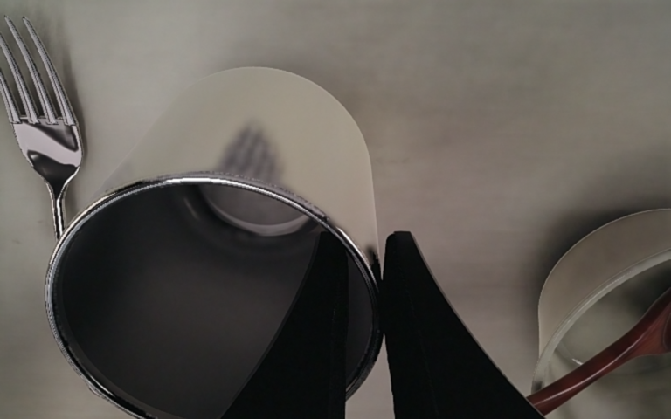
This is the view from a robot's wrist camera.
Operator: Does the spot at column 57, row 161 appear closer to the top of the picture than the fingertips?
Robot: Yes.
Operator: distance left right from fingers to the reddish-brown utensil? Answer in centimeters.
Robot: 11.3 cm right.
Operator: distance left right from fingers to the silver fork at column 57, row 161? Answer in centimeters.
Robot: 11.5 cm left.
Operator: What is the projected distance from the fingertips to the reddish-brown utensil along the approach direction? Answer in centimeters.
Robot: 5.0 cm.
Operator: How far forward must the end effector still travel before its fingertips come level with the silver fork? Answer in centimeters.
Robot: 9.3 cm.
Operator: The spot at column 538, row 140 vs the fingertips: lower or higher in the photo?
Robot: Higher.
